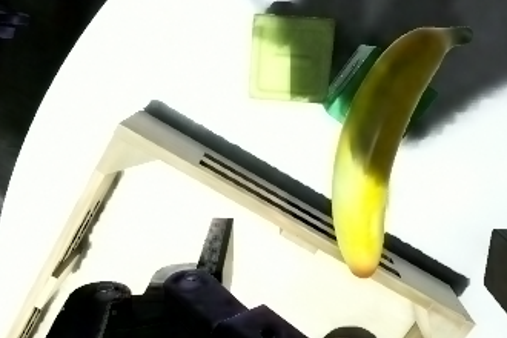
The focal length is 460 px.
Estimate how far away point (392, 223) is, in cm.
37.6
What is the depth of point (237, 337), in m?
0.082
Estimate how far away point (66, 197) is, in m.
0.376
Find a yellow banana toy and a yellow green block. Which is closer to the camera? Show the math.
Yellow banana toy: pixel (375, 151), depth ≈ 26.9 cm
Yellow green block: pixel (301, 62), depth ≈ 29.6 cm
Comparison: 26.9 < 29.6
Closer to the camera: yellow banana toy
